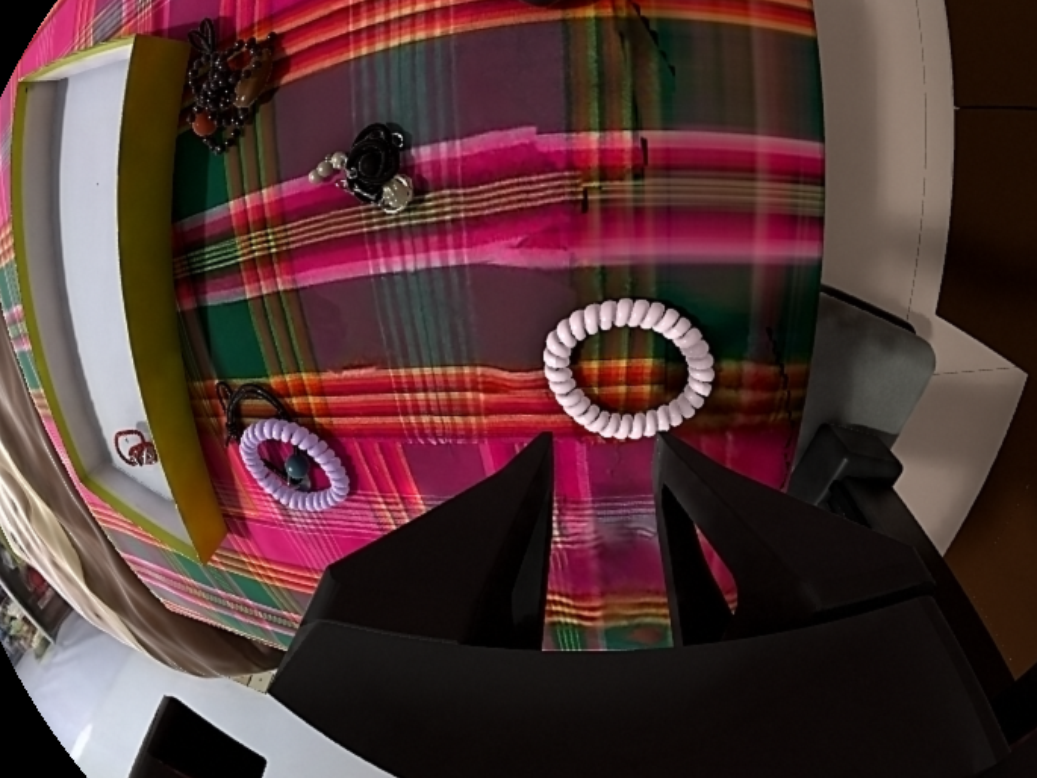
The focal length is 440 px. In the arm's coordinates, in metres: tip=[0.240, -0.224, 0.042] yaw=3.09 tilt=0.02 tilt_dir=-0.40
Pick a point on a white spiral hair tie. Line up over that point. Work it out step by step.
White spiral hair tie: pixel (689, 348)
Spot straight below the gripper: (599, 371)
Offset right in the image ≈ 0.030 m
Offset up in the image ≈ 0.013 m
Image right, in the arm's axes = (cos(yaw), sin(yaw)) = (cos(3.09), sin(3.09)) = (-0.999, 0.052)
Image up, in the arm's axes = (-sin(yaw), cos(yaw)) = (-0.052, -0.999)
Move = offset right · image right + offset up · image up = 0.030 · (-0.999, 0.052) + 0.013 · (-0.052, -0.999) = (-0.031, -0.011) m
Goal = tip + move = (0.240, -0.224) + (-0.031, -0.011) = (0.209, -0.235) m
Length of the move = √((-0.031)² + (-0.011)²) = 0.033 m
Lined up before the move (within 0.02 m)? 0.033 ≥ 0.02, so no
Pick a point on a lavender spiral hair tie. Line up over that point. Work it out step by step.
Lavender spiral hair tie: pixel (329, 498)
Spot straight below the gripper: (599, 371)
Offset right in the image ≈ -0.126 m
Offset up in the image ≈ -0.065 m
Image right, in the arm's axes = (cos(yaw), sin(yaw)) = (cos(3.09), sin(3.09)) = (-0.999, 0.052)
Image up, in the arm's axes = (-sin(yaw), cos(yaw)) = (-0.052, -0.999)
Move = offset right · image right + offset up · image up = -0.126 · (-0.999, 0.052) + (-0.065) · (-0.052, -0.999) = (0.129, 0.058) m
Goal = tip + move = (0.240, -0.224) + (0.129, 0.058) = (0.369, -0.166) m
Length of the move = √(0.129² + 0.058²) = 0.141 m
Lined up before the move (within 0.02 m)? 0.141 ≥ 0.02, so no
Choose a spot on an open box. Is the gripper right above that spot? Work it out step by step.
Open box: pixel (94, 326)
Spot straight below the gripper: (599, 371)
Offset right in the image ≈ -0.299 m
Offset up in the image ≈ 0.029 m
Image right, in the arm's axes = (cos(yaw), sin(yaw)) = (cos(3.09), sin(3.09)) = (-0.999, 0.052)
Image up, in the arm's axes = (-sin(yaw), cos(yaw)) = (-0.052, -0.999)
Move = offset right · image right + offset up · image up = -0.299 · (-0.999, 0.052) + 0.029 · (-0.052, -0.999) = (0.297, -0.045) m
Goal = tip + move = (0.240, -0.224) + (0.297, -0.045) = (0.537, -0.269) m
Length of the move = √(0.297² + (-0.045)²) = 0.300 m
Lined up (within 0.02 m)? 0.300 ≥ 0.02, so no
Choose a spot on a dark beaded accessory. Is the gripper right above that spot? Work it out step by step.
Dark beaded accessory: pixel (209, 97)
Spot straight below the gripper: (599, 371)
Offset right in the image ≈ -0.139 m
Offset up in the image ≈ 0.115 m
Image right, in the arm's axes = (cos(yaw), sin(yaw)) = (cos(3.09), sin(3.09)) = (-0.999, 0.052)
Image up, in the arm's axes = (-sin(yaw), cos(yaw)) = (-0.052, -0.999)
Move = offset right · image right + offset up · image up = -0.139 · (-0.999, 0.052) + 0.115 · (-0.052, -0.999) = (0.133, -0.122) m
Goal = tip + move = (0.240, -0.224) + (0.133, -0.122) = (0.373, -0.346) m
Length of the move = √(0.133² + (-0.122)²) = 0.180 m
Lined up (within 0.02 m)? 0.180 ≥ 0.02, so no
